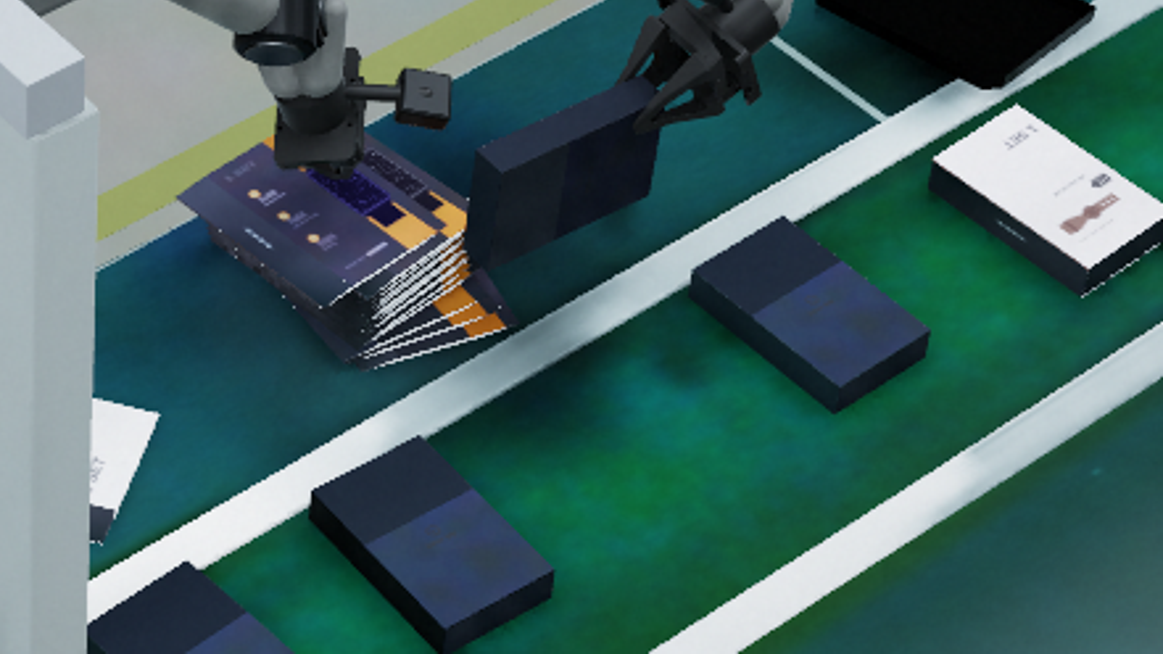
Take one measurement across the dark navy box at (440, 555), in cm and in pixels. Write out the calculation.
True span ≈ 17.6 cm
Edge pixels: (353, 468), (507, 622)
Span in the image = √((507 − 353)² + (622 − 468)²) = 218 px
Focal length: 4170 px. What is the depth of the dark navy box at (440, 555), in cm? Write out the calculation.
Depth = focal length × true span / span in the image = 4170 × 17.6 / 218 = 336.7 cm
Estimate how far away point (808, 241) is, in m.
3.473
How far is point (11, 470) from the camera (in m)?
2.433
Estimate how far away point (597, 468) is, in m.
3.310
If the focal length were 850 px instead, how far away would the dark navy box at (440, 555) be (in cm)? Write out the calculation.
Depth = focal length × true span / span in the image = 850 × 17.6 / 218 = 68.6 cm
